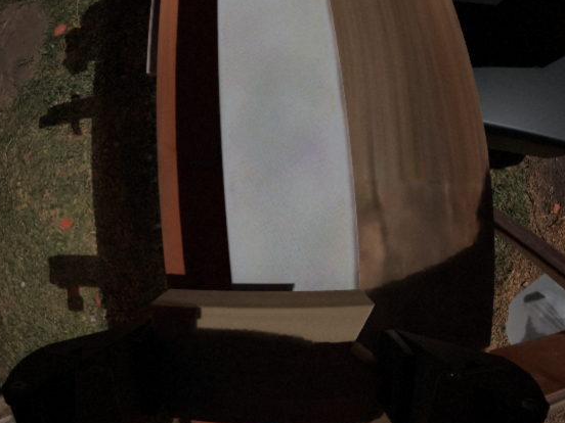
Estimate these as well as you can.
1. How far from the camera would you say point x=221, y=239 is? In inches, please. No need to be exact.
7 inches
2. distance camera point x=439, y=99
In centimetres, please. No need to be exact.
19 centimetres
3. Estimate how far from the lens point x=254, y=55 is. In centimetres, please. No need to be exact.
14 centimetres
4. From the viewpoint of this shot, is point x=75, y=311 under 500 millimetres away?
No
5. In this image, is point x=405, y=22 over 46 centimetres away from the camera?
No
